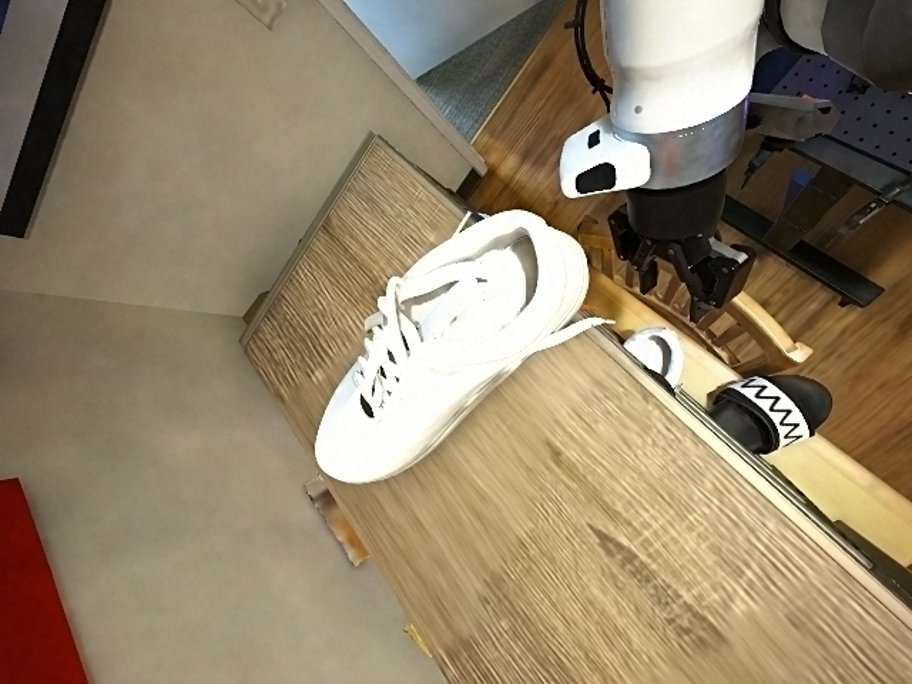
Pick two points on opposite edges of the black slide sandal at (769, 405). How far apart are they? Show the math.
Physical size ≈ 12.5 cm
Opposite edges: (757, 376), (785, 445)
Size in the image = √((785 - 757)² + (445 - 376)²) = 74 px
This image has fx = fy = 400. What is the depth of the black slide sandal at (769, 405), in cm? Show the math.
Distance from the camera = focal length · physical size / size in the image = 400 · 12.5 / 74 = 67.6 cm
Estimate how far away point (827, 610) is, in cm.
23.6
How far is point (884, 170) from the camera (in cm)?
65.6
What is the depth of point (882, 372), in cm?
122.4
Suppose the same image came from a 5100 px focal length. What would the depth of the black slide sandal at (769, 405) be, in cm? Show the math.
Distance from the camera = focal length · physical size / size in the image = 5100 · 12.5 / 74 = 861.5 cm
